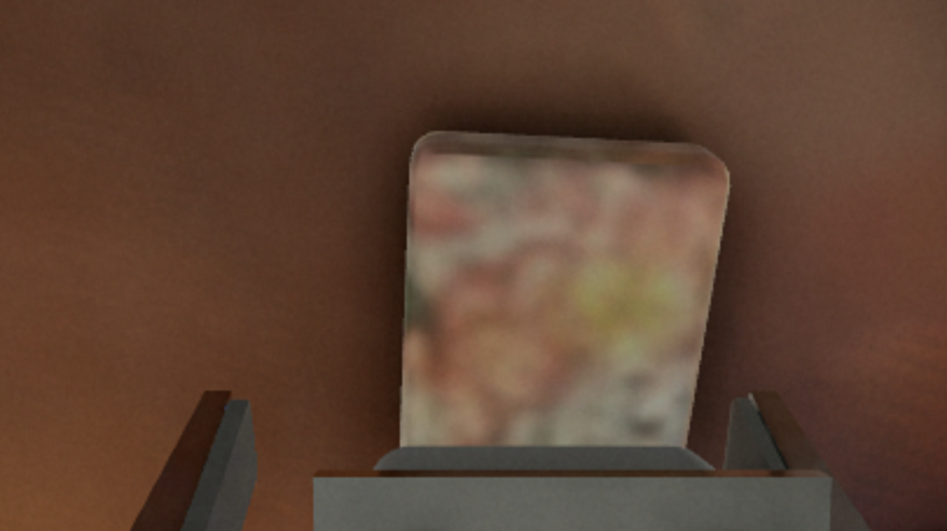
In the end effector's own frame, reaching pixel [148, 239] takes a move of 6 centimetres left, 1 centimetre up and 5 centimetres forward.
